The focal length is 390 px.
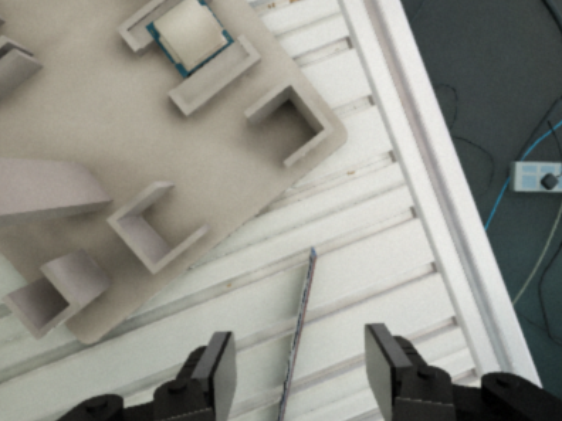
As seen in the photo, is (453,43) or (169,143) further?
(453,43)

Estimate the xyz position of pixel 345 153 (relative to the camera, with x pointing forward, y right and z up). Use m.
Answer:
(0.255, 0.042, 0.037)

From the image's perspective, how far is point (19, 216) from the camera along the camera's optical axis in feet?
0.540

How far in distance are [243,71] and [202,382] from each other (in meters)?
0.177

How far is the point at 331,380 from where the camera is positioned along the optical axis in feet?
0.879

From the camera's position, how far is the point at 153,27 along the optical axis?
23.0cm

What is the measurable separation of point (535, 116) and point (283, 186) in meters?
1.083

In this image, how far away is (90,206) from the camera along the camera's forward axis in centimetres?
22.4

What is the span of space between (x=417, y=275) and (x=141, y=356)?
19.4 centimetres

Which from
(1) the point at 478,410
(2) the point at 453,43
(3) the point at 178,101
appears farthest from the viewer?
(2) the point at 453,43

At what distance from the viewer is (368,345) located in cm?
14.3

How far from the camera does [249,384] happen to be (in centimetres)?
26.8

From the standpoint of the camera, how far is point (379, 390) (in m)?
0.128

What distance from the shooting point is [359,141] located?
0.254m

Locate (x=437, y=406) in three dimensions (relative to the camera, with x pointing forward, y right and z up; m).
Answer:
(0.082, 0.033, -0.041)

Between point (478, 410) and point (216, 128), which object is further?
point (216, 128)

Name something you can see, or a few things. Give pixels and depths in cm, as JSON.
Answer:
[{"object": "silver processor chip", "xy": [196, 33], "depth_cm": 22.7}, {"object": "blue memory module", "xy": [285, 391], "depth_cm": 24.1}]

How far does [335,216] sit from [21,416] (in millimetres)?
242
